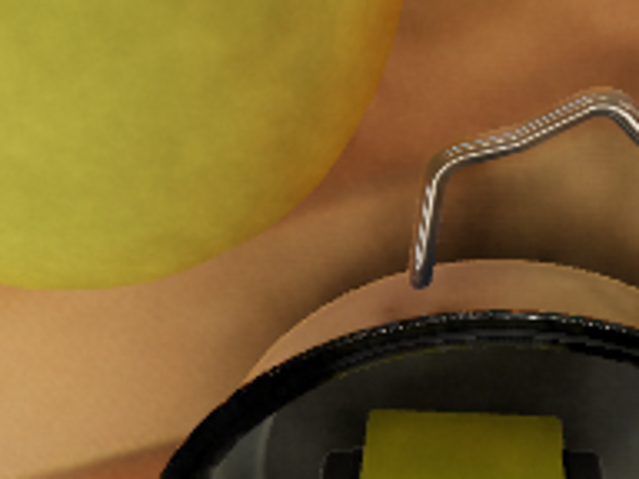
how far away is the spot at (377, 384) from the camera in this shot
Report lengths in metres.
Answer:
0.158 metres
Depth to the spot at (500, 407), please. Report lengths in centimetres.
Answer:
15.7 centimetres
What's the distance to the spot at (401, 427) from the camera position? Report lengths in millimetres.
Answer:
152 millimetres
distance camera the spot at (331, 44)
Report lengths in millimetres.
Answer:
89 millimetres
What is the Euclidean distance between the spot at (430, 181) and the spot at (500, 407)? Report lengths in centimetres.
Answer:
5.4 centimetres
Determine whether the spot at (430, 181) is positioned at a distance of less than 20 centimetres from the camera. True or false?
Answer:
true
